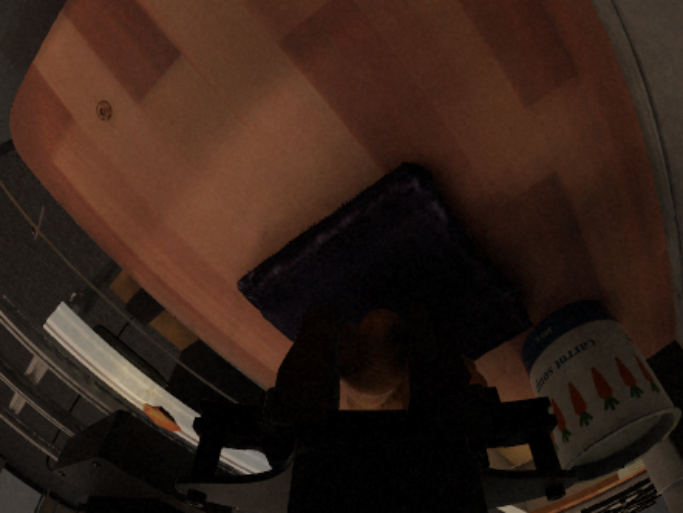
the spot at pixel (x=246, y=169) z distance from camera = 5.5 in.
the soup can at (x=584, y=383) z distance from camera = 5.2 in.
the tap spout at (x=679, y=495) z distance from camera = 7.4 in.
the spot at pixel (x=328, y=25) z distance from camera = 4.2 in.
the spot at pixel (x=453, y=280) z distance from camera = 5.7 in.
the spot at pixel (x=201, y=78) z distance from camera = 4.7 in.
